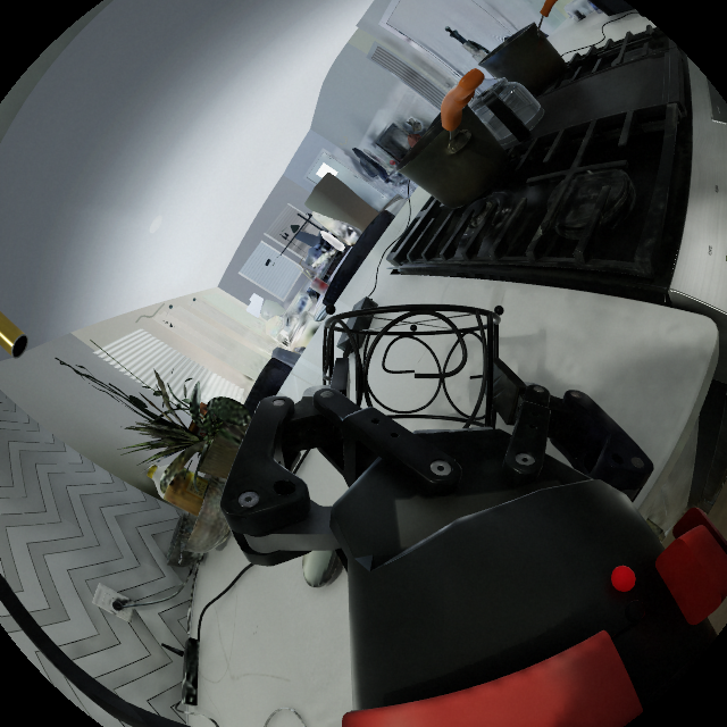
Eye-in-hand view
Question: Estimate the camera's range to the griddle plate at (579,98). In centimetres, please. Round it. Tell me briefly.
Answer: 28 cm.

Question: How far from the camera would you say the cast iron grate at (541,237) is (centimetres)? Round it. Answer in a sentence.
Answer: I'd estimate 25 cm.

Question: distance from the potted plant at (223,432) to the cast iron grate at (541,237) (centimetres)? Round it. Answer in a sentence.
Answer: I get 67 cm.

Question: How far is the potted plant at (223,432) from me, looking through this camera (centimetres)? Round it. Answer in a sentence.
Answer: It's roughly 63 cm from the lens.

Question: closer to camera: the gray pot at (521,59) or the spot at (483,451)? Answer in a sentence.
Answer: Pretty sure it's the spot at (483,451).

